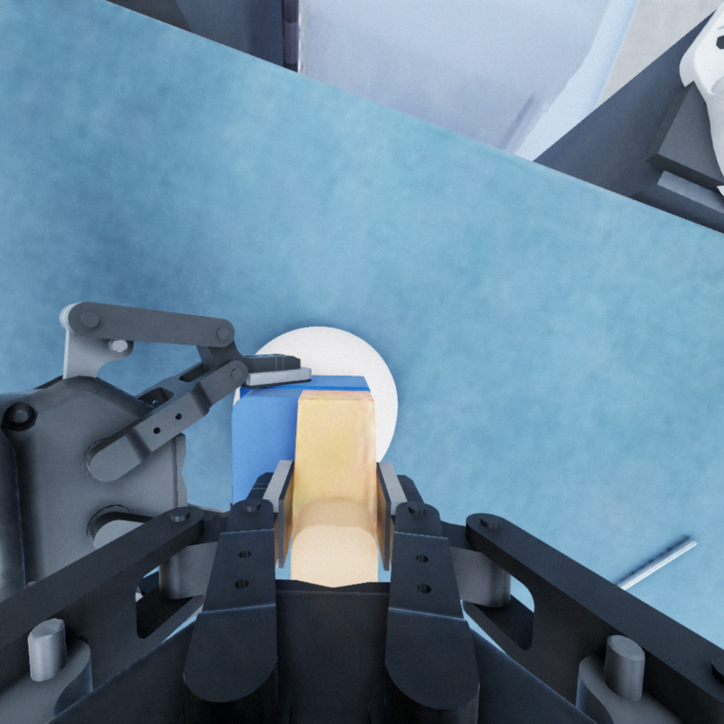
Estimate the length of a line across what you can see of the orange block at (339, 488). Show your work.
Real size ≈ 3.0 cm
Endpoints: (293, 488), (377, 488)
Apparent size = 377 - 293 = 84 px
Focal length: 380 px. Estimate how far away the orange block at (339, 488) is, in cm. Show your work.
Distance from the camera = focal length · real size / apparent size = 380 · 3.0 / 84 = 13.6 cm
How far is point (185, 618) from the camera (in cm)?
9.7
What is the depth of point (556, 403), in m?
0.270
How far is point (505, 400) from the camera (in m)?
0.270
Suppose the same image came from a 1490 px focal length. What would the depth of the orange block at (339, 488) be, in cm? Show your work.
Distance from the camera = focal length · real size / apparent size = 1490 · 3.0 / 84 = 53.2 cm
